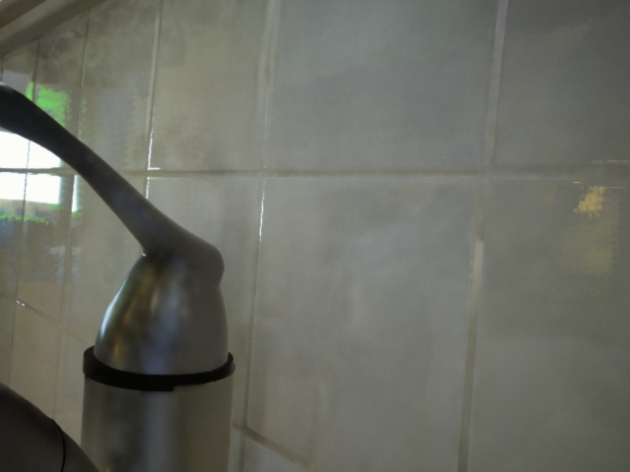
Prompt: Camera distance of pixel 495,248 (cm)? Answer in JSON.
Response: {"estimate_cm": 17.8}

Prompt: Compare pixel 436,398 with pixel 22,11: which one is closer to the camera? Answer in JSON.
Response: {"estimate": "pixel 436,398"}

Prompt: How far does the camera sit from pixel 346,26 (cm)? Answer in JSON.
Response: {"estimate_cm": 23.1}

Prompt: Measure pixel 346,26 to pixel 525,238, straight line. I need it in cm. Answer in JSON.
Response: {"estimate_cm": 10.9}

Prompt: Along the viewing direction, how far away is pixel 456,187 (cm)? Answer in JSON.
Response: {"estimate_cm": 18.9}

